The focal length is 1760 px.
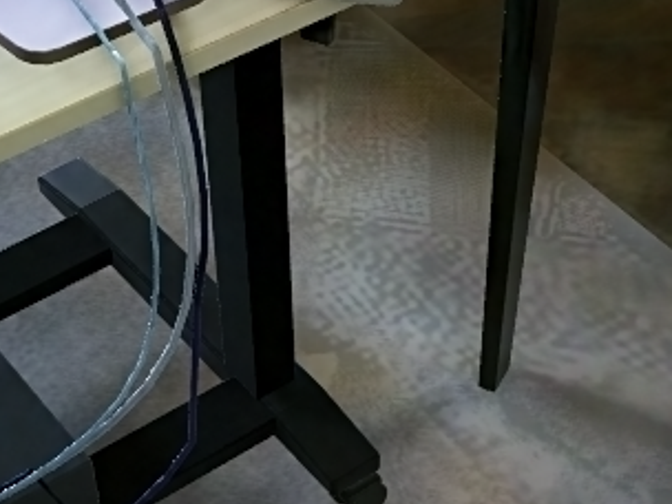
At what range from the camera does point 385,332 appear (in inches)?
81.84

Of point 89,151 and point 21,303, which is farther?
point 89,151

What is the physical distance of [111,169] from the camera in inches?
90.32

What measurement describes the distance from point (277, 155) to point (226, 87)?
0.10 metres

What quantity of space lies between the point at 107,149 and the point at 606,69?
694mm

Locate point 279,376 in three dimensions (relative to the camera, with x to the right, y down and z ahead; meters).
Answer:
(-0.060, 0.132, 1.853)

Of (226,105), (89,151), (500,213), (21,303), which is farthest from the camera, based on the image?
(89,151)

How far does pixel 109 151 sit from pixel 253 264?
0.66 metres

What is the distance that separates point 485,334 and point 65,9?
79.9 cm

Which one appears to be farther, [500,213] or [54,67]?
[500,213]

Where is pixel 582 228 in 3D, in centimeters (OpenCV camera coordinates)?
(30.8, -2.9, 220.1)

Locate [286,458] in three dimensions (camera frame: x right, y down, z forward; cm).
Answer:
(-5.5, 22.9, 194.4)

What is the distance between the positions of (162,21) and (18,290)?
79.3 cm

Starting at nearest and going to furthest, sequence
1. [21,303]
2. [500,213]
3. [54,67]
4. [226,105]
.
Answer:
[54,67], [226,105], [500,213], [21,303]

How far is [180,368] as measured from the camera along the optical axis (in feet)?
6.70

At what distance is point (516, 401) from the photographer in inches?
78.74

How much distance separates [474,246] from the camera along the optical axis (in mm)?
2181

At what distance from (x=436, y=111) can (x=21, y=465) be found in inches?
35.48

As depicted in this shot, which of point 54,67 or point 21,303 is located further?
point 21,303

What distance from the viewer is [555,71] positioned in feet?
7.97

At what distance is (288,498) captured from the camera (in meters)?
1.91

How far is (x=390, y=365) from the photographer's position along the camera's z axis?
6.696ft

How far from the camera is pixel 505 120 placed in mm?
1732
